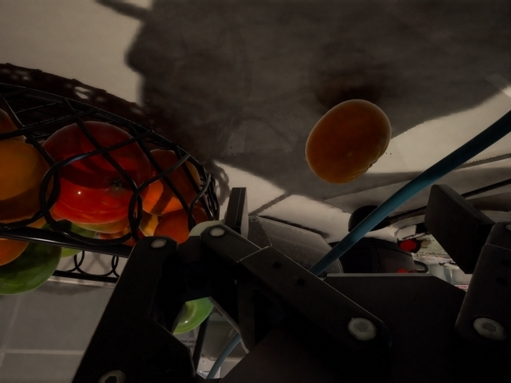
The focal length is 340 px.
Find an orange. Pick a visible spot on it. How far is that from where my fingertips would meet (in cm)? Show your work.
Where the fingertips would meet: pixel (332, 194), depth ≈ 16.9 cm
Orange: pixel (355, 132), depth ≈ 18.4 cm
Ahead = object depth − fingertip depth = 18.4 − 16.9 = 1.5 cm
Right of the fingertips ≈ 1.6 cm
Down from the fingertips ≈ -3.3 cm
Distance = √(ahead² + right² + down²) = √(1.5² + 1.6² + (-3.3)²) = 4.0 cm
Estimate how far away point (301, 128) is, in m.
0.249
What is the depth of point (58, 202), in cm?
20.1
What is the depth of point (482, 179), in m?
0.298
